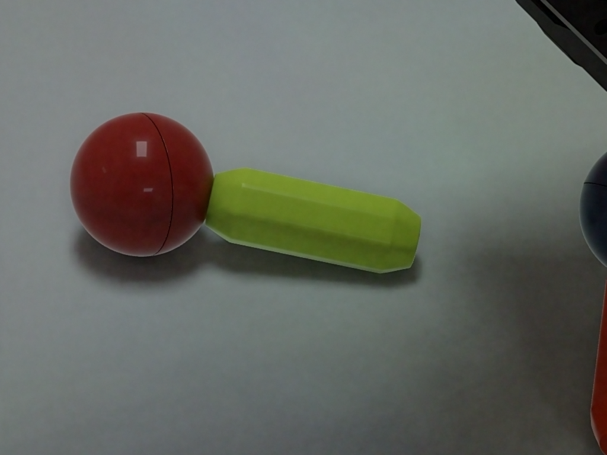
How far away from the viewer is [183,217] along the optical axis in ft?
1.465

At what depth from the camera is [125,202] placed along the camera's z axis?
1.447ft

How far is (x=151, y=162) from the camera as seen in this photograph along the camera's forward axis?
1.448 feet

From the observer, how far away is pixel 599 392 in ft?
1.317

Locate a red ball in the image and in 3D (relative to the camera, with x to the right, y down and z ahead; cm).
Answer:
[133, 172], at (-3.9, -1.3, 44.1)

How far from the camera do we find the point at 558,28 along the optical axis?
1.366ft

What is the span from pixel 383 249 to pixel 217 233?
0.040 metres

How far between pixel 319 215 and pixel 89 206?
0.054 metres

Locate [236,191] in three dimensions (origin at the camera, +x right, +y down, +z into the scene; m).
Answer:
(-0.016, -0.009, 0.451)

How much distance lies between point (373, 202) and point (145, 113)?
0.059 meters

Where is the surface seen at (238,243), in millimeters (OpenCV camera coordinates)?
(-16, 4, 458)

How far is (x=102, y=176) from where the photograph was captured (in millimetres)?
442

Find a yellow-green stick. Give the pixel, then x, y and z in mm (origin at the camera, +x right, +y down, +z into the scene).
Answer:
(277, 203), at (-6, -6, 451)

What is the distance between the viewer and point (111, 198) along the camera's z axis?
44.2cm

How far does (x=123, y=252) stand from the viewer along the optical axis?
45.3 cm
